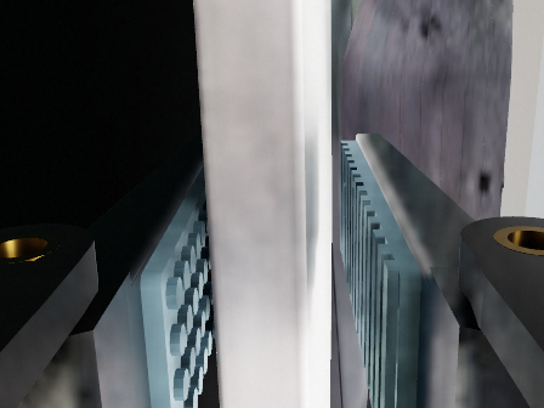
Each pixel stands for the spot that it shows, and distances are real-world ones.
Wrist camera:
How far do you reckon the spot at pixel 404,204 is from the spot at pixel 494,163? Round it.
31 centimeters.
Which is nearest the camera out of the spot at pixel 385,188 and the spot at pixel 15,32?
The spot at pixel 385,188.
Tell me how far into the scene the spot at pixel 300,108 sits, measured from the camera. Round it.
7 centimeters.
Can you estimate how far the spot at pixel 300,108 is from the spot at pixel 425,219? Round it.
2 centimeters.
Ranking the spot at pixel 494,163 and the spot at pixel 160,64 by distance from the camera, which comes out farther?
The spot at pixel 494,163.
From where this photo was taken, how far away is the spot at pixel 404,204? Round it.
7 centimeters.
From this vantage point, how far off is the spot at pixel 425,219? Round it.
7 centimeters.
